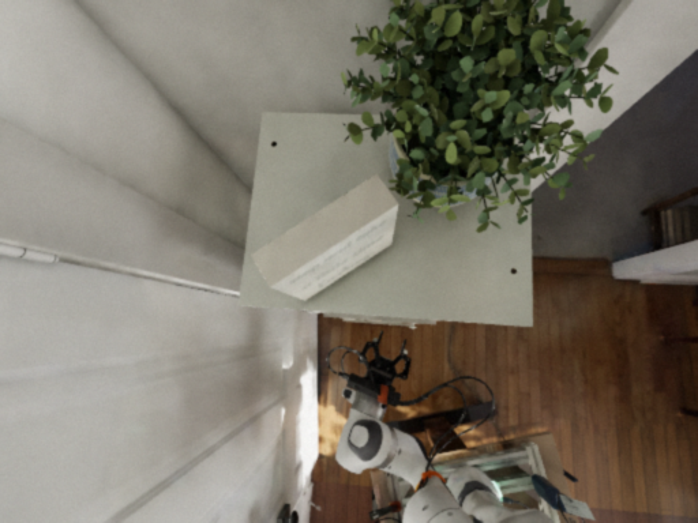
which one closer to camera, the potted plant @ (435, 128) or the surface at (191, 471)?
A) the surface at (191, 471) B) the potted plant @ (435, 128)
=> B) the potted plant @ (435, 128)
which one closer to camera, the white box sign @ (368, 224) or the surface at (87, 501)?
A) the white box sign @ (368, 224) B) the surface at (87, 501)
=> A) the white box sign @ (368, 224)
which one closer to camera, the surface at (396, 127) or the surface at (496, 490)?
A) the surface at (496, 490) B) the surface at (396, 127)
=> B) the surface at (396, 127)
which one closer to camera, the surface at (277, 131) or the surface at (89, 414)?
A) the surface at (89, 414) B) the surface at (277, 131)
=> A) the surface at (89, 414)
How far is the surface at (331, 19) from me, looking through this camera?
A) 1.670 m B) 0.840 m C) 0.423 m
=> C) 0.423 m
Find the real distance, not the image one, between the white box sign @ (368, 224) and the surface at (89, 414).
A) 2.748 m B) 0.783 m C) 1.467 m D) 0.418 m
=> D) 0.418 m
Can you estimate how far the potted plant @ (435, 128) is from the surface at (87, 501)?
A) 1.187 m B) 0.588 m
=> B) 0.588 m
